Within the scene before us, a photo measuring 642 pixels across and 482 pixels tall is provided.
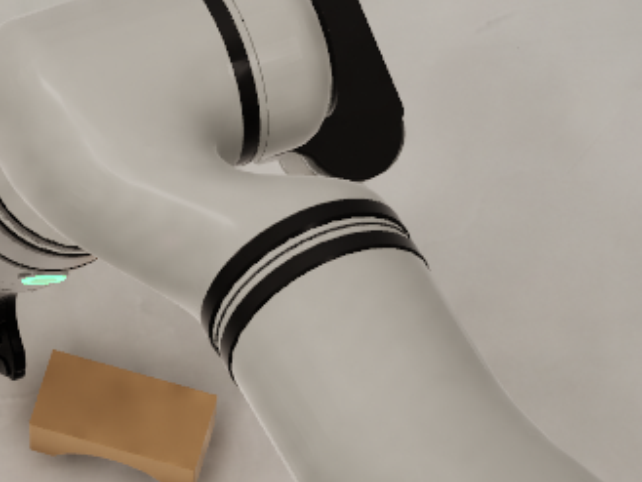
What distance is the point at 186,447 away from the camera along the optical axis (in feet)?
5.726

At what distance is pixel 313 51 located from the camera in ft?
4.448

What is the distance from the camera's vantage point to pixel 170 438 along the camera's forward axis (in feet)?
5.729

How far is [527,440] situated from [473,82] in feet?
1.872

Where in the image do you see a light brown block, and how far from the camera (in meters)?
(114, 430), 1.746 meters

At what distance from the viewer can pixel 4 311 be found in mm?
1608

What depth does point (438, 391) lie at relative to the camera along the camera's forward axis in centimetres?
127.8

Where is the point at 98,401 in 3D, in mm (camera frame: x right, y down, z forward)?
(-76, 55, 1750)

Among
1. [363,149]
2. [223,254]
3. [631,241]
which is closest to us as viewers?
[223,254]

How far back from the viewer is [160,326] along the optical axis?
179.0cm

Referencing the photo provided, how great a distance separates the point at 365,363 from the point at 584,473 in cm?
6.3

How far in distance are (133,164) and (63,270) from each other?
0.181 m

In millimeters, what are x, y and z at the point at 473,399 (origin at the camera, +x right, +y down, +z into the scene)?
(38, 40, 1279)

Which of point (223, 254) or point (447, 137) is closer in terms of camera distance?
point (223, 254)

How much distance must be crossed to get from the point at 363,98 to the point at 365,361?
0.789ft

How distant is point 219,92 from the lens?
4.411 ft

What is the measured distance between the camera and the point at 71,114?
1.329 m
